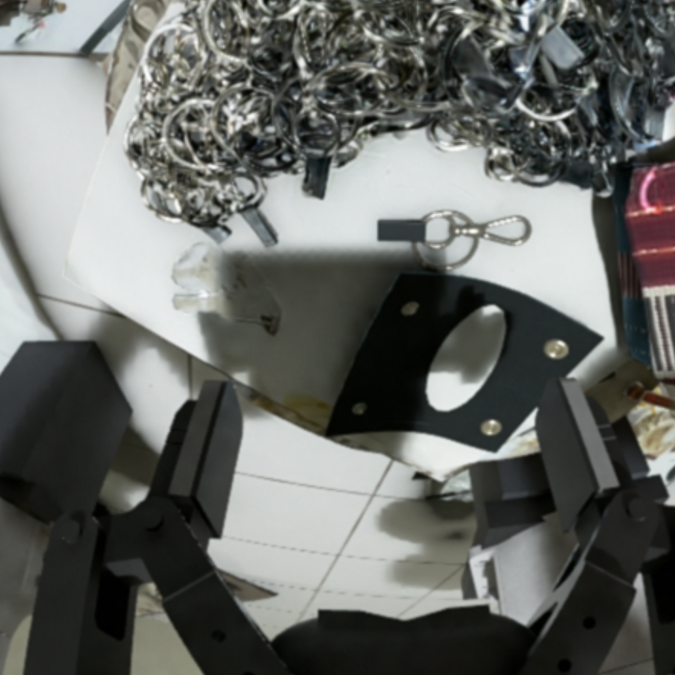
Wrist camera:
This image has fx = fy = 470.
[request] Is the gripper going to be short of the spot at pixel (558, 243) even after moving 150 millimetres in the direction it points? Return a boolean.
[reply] False
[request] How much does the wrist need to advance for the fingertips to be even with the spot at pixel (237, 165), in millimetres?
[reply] 72 millimetres
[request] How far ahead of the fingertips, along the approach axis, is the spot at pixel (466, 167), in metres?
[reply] 0.092 metres
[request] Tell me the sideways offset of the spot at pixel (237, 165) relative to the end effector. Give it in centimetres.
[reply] Left 5.5 centimetres
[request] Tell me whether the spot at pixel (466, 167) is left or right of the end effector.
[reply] Right
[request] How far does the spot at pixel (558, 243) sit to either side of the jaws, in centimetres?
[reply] Right 8.2 centimetres
